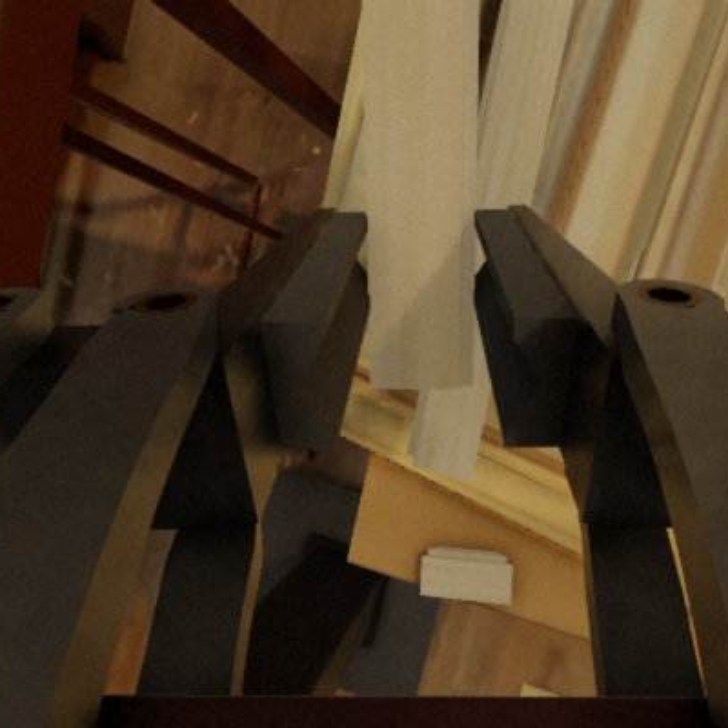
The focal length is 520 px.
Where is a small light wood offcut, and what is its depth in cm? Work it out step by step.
Location: (479, 572)
Opposite edges: (420, 569), (511, 579)
Size in the image = sqrt((511 - 420)**2 + (579 - 569)**2) = 92 px
Actual size ~ 4.8 cm
Depth = focal length * actual size / size in the image = 520 * 4.8 / 92 = 27.1 cm
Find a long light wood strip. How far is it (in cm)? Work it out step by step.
Location: (399, 108)
Opposite edges: (366, 194), (476, 194)
Size in the image = 476 - 366 = 110 px
Actual size ~ 2.4 cm
Depth = focal length * actual size / size in the image = 520 * 2.4 / 110 = 11.3 cm
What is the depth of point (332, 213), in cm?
11.2
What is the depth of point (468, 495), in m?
0.259
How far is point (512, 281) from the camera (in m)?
0.074
